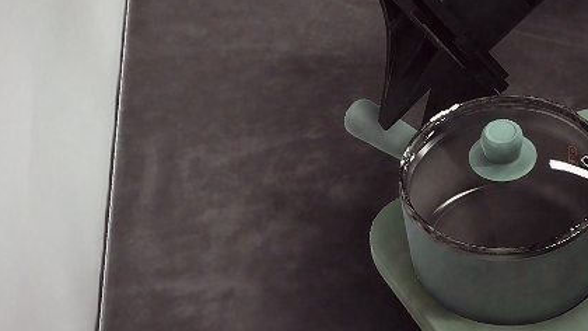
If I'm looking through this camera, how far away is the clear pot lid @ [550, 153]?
39.5in

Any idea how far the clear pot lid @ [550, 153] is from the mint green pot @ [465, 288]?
4.6in

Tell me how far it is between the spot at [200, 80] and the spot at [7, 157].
15.7in

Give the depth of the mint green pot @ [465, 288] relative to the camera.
39.8in

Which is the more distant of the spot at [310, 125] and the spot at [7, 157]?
the spot at [310, 125]

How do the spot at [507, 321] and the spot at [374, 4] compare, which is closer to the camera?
the spot at [507, 321]

